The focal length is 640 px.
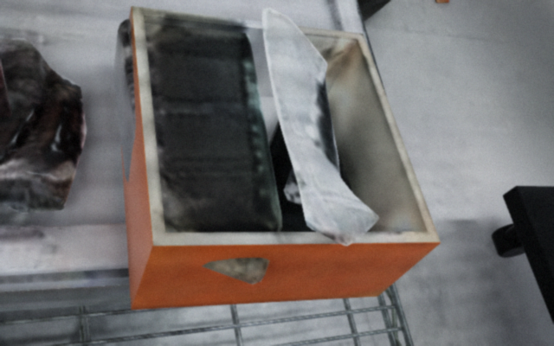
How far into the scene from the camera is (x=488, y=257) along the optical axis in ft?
2.718

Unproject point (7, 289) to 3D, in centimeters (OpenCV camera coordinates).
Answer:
(-12.0, 5.2, 28.4)

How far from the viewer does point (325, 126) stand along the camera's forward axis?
12.08 inches

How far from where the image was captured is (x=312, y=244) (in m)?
0.266

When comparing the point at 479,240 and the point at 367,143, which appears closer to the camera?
the point at 367,143

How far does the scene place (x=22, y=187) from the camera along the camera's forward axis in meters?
0.271

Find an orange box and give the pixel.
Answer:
[374, 233]

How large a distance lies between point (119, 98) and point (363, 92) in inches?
5.08

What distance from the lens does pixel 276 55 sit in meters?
0.308

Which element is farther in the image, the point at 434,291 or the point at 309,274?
the point at 434,291

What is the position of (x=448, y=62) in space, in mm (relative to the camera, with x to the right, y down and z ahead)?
(268, -172, 997)

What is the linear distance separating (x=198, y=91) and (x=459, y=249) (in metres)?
0.597

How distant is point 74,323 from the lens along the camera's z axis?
0.583 meters

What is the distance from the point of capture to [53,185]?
27.6cm

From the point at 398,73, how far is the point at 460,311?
35.8 centimetres

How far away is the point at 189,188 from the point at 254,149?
0.130 feet

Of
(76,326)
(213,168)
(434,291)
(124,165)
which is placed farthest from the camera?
(434,291)

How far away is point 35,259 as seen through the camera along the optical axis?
28.0 cm
